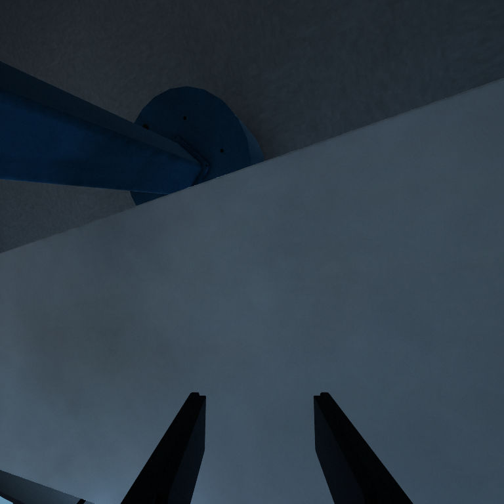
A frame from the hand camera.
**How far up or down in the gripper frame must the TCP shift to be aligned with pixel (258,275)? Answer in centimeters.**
Go 6.2 centimeters up.

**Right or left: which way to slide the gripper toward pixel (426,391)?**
Should be right.

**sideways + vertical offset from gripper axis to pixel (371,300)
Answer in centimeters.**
Go 13.4 centimeters right and 3.4 centimeters up.

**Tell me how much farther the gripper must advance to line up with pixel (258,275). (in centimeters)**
It's 17.3 centimeters.

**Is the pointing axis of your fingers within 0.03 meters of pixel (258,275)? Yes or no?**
No.

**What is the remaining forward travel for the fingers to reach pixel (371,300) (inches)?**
That'd be 5.5 inches.

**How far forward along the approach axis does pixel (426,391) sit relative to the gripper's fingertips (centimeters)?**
About 15.4 centimeters.

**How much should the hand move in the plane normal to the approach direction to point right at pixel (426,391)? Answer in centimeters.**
You'd move 19.8 centimeters right and 7.1 centimeters down.

